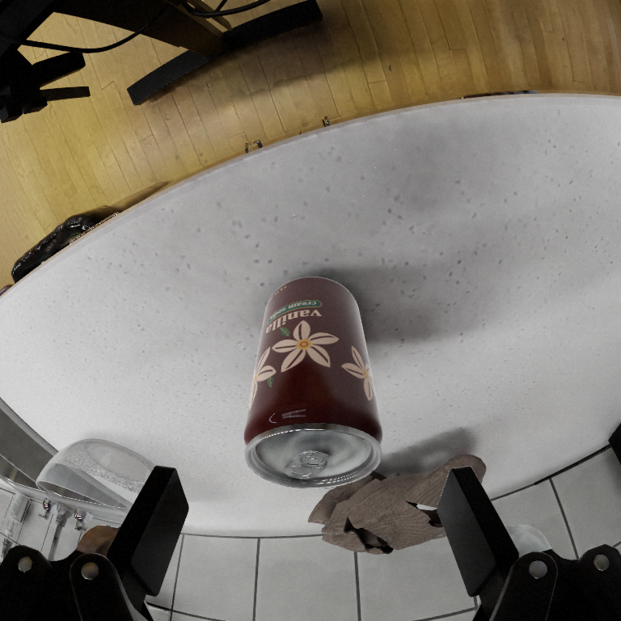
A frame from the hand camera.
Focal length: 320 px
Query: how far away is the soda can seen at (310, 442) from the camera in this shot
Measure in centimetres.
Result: 11.0 cm.
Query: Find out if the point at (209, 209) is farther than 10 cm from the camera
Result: Yes.
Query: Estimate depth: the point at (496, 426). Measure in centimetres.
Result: 29.3 cm.
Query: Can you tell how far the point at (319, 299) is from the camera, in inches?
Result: 6.2 in.
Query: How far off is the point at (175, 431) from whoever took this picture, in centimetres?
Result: 28.9 cm.
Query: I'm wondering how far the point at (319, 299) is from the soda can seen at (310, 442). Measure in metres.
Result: 0.072 m.
